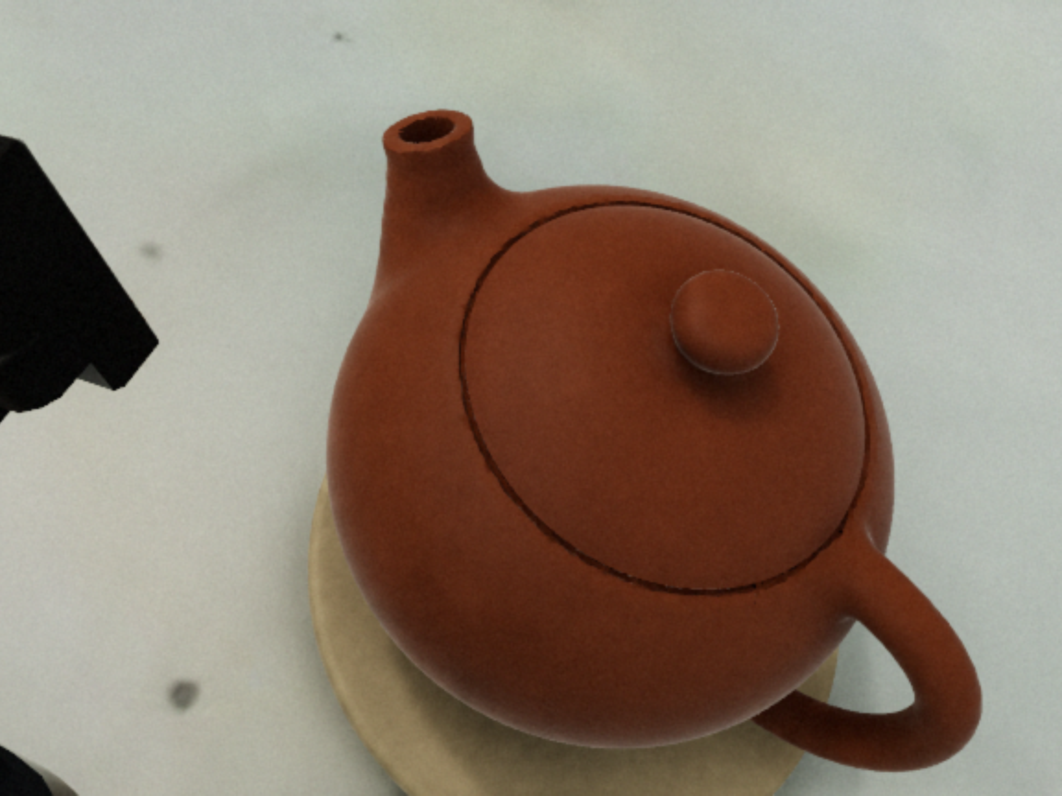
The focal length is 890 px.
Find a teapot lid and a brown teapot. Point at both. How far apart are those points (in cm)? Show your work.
Teapot lid: at (635, 389), depth ≈ 10.7 cm
Brown teapot: at (506, 592), depth ≈ 10.6 cm
Difference in the image plane ≈ 2.9 cm
Depth difference = 10.7 − 10.6 = 0.1 cm
Distance = √(difference in the image plane² + depth difference²) = √(2.9² + 0.1²) = 2.9 cm
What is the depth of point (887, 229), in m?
0.24
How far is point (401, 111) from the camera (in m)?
0.21
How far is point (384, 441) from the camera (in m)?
0.11
